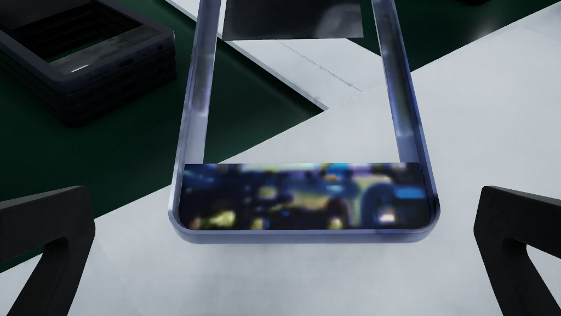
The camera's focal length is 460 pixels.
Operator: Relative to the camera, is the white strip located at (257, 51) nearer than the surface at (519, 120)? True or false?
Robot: false
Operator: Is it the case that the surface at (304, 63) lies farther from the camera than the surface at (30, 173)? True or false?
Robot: true
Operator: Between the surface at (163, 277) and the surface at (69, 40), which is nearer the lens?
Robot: The surface at (163, 277) is closer.
